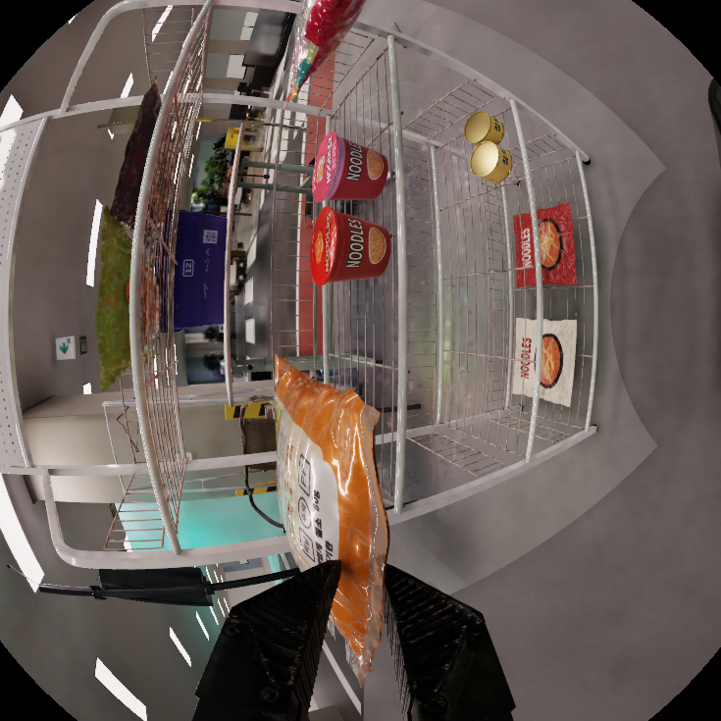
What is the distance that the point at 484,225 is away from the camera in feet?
2.98

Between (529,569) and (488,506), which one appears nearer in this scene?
(529,569)

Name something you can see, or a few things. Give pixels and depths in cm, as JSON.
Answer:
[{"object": "gold tin", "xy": [494, 167], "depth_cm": 43.9}, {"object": "red container", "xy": [360, 175], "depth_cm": 32.2}, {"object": "white wire rack", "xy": [269, 545], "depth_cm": 27.9}, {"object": "pink snack bag", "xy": [331, 18], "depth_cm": 13.3}]

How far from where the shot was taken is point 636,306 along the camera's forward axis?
0.50m

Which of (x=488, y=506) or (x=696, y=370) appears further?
(x=488, y=506)

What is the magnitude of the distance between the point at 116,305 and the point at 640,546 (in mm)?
1054

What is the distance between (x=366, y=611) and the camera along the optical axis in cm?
10.3

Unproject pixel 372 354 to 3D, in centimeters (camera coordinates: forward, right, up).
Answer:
(166.7, 6.3, 3.1)

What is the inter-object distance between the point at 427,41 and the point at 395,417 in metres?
1.94

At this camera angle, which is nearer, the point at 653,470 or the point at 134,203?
the point at 134,203

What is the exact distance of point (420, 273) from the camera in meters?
1.25

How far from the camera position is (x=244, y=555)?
0.876 feet

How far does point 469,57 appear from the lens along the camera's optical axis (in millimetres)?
776

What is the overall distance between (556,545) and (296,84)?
3.663 ft

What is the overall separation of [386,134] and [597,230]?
1.29 meters

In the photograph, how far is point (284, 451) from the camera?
0.16 metres

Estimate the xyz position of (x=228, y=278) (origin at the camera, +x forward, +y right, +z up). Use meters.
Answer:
(1.062, -0.489, 0.306)

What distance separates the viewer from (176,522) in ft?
0.92
